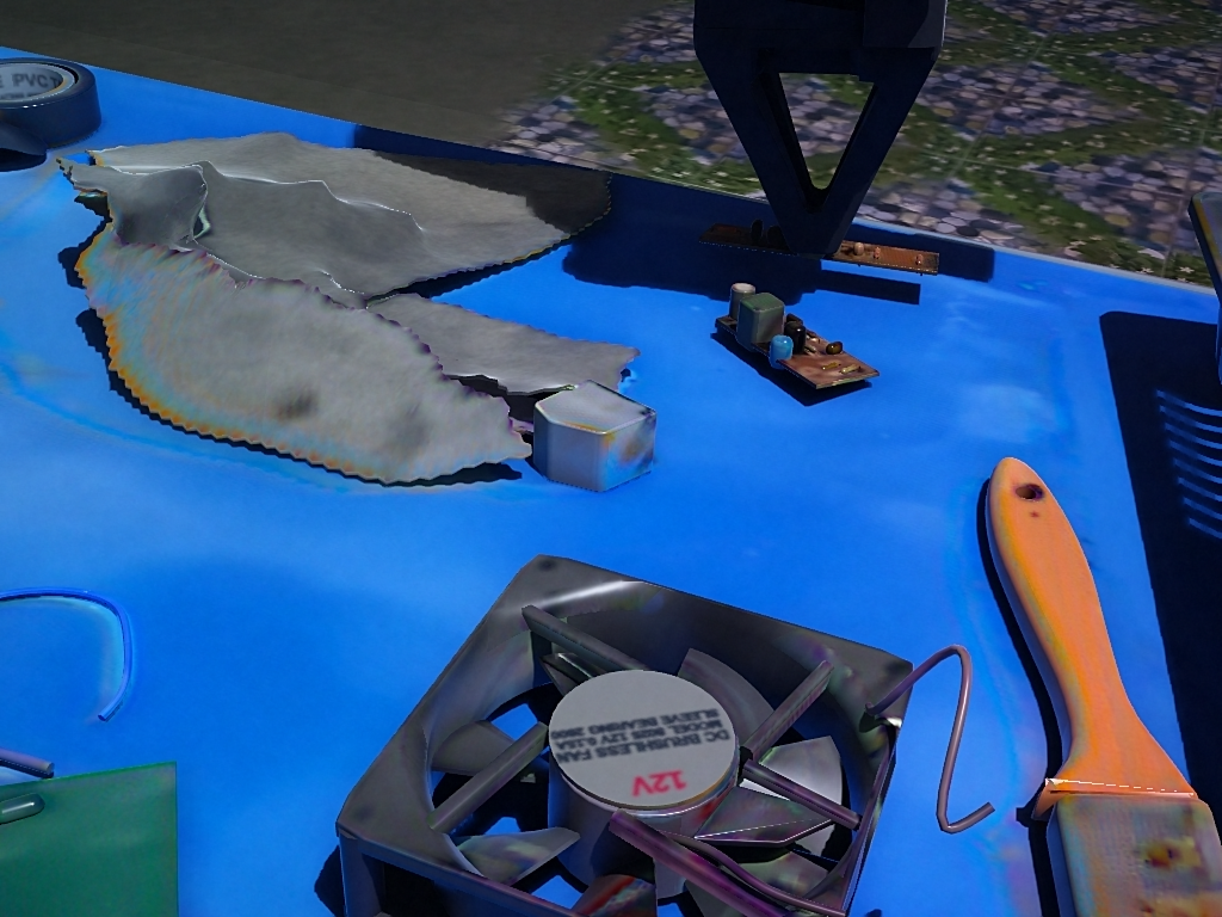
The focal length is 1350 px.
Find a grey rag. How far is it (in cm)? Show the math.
Pixel: (302, 257)
Edges: (77, 276), (557, 334)
Size in pixels = √((557 − 77)² + (334 − 276)²) = 483 px
Real size ≈ 13.3 cm
Depth = focal length × real size / size in pixels = 1350 × 13.3 / 483 = 37.2 cm
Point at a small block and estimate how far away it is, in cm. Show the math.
Pixel: (600, 453)
Edges: (533, 430), (655, 440)
Size in pixels = √((655 − 533)² + (440 − 430)²) = 122 px
Real size ≈ 3.0 cm
Depth = focal length × real size / size in pixels = 1350 × 3.0 / 122 = 33.2 cm
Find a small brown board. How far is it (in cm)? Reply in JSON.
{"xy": [755, 325], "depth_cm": 38.4}
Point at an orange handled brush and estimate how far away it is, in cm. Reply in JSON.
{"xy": [1140, 848], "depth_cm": 23.5}
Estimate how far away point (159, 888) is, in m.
0.23
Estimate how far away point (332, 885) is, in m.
0.23
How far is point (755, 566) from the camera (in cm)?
31.4
